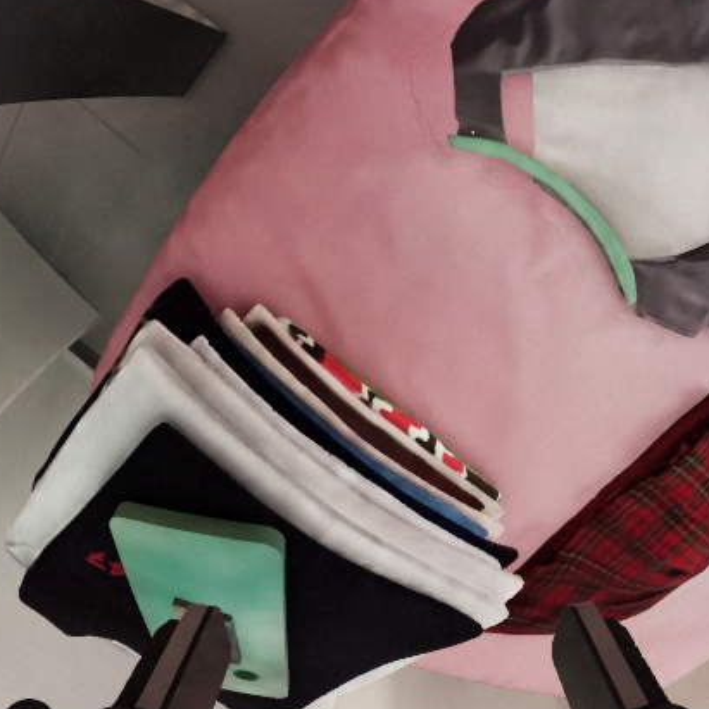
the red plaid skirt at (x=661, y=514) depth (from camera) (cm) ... 33.0
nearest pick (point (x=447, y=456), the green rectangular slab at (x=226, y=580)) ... green rectangular slab at (x=226, y=580)
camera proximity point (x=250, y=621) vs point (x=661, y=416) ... point (x=250, y=621)
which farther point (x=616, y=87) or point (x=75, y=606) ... point (x=75, y=606)
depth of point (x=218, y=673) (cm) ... 9.2
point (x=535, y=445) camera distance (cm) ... 32.4
